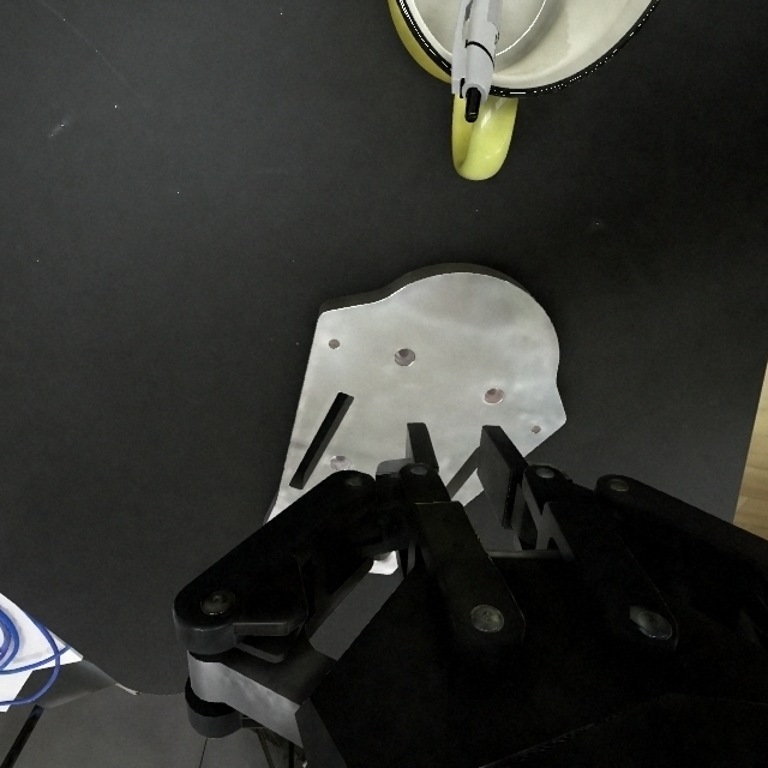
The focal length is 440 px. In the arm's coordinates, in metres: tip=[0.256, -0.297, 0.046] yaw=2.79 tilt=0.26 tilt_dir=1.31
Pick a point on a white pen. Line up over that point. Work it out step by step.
White pen: at (483, 52)
Spot straight below the gripper: (418, 320)
Offset right in the picture ~ 0.002 m
Offset up in the picture ~ 0.126 m
Picture right, in the arm's axes = (cos(yaw), sin(yaw)) = (cos(2.79), sin(2.79)) = (-0.939, 0.344)
Picture up, in the arm's axes = (-sin(yaw), cos(yaw)) = (-0.344, -0.939)
Move = offset right * picture right + offset up * picture up = 0.002 * (-0.939, 0.344) + 0.126 * (-0.344, -0.939) = (-0.045, -0.118) m
New position = tip + move = (0.256, -0.297) + (-0.045, -0.118) = (0.211, -0.415) m
Distance to move = sqrt((-0.045)**2 + (-0.118)**2) = 0.126 m
Lined up already (within 0.02 m)? 0.126 >= 0.02, so no
